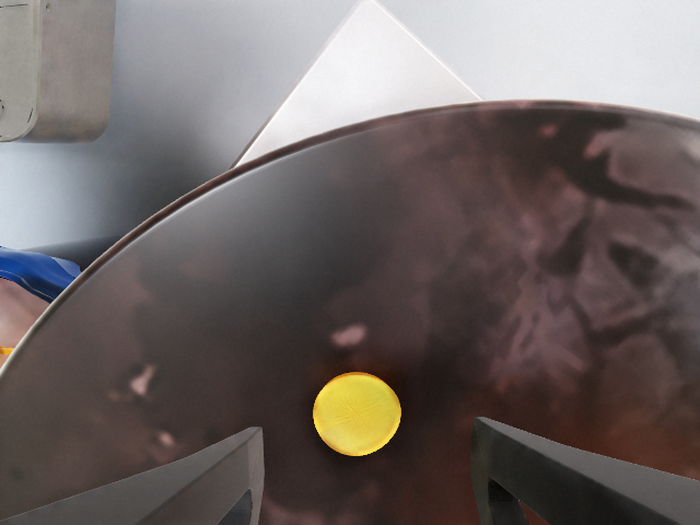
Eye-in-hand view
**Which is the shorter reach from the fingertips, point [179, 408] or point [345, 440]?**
point [345, 440]

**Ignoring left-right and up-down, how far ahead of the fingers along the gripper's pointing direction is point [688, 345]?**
29 mm

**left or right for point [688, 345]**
right

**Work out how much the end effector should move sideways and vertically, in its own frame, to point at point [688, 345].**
right 90 mm and up 14 mm

